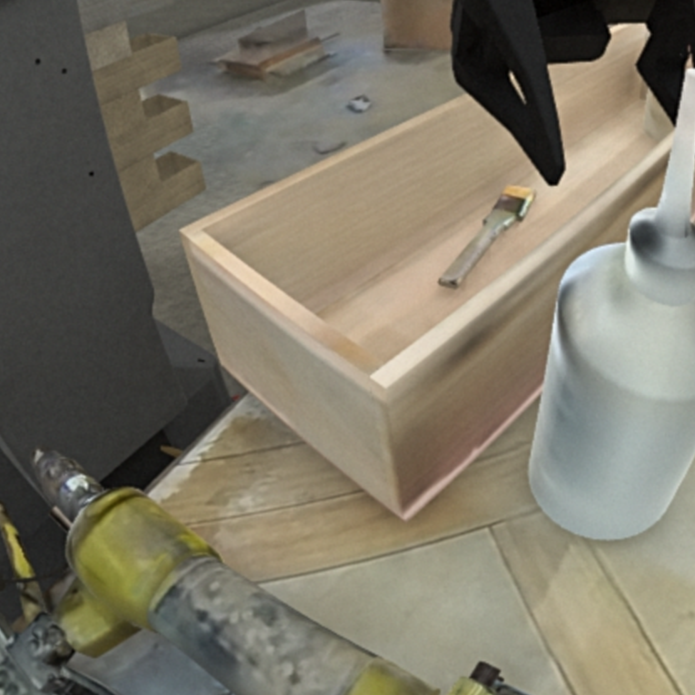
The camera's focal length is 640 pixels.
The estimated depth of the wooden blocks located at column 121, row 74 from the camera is 152.4cm.
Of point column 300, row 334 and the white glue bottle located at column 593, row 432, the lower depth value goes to the white glue bottle located at column 593, row 432.
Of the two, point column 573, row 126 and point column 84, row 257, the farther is point column 573, row 126.
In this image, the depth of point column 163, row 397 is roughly 55.9cm.
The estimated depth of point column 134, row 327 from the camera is 50.3cm.
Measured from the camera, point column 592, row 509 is 26.0cm away.
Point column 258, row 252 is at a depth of 35.9cm.
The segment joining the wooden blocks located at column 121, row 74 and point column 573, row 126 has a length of 138.6cm.
